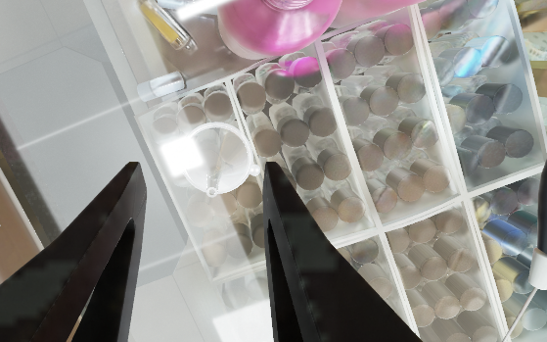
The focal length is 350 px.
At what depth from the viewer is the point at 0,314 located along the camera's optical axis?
1.83 inches

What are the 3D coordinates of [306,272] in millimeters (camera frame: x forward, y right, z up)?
(60, 4, -16)

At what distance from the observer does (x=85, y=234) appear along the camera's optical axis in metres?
0.062

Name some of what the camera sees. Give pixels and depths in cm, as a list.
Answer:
- small clear plastic funnel (216,172): 11.3 cm

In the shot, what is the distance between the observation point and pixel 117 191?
7.6 centimetres

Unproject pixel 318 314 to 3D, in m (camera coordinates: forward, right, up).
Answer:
(0.053, 0.005, -0.020)

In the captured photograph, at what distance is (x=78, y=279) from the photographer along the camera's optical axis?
0.187 ft

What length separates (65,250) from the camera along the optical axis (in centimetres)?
5.8

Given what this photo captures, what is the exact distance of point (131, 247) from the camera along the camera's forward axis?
0.086m

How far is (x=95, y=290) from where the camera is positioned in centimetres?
8.2

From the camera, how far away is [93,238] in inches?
2.44
